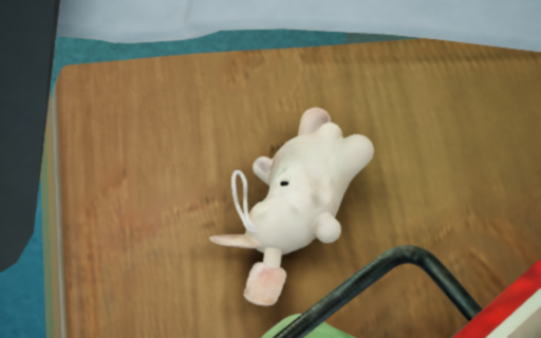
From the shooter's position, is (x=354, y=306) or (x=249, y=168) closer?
(x=354, y=306)

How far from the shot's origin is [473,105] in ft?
2.38

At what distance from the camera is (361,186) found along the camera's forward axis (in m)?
0.69

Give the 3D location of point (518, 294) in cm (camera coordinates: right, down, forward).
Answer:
(9.8, 4.9, 55.5)

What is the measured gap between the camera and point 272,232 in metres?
0.65

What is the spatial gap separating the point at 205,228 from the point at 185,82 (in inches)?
3.64

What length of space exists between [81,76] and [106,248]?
0.11 meters

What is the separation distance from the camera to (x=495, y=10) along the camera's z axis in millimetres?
242

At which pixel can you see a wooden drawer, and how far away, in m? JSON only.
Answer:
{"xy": [515, 308], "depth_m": 0.550}

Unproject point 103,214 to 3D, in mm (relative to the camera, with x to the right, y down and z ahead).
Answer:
(-80, 22, 675)

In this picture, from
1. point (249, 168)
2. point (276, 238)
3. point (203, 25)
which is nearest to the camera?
point (203, 25)

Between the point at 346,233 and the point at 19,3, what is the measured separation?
18.65 inches

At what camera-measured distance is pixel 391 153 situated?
0.70 metres

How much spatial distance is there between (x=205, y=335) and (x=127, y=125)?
12.9cm

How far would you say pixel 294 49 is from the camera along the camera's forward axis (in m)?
0.74

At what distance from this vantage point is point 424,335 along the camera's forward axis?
64.1 cm

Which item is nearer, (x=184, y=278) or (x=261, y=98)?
(x=184, y=278)

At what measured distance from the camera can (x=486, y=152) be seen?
2.319ft

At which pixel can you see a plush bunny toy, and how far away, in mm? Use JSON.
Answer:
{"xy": [308, 191], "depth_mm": 646}
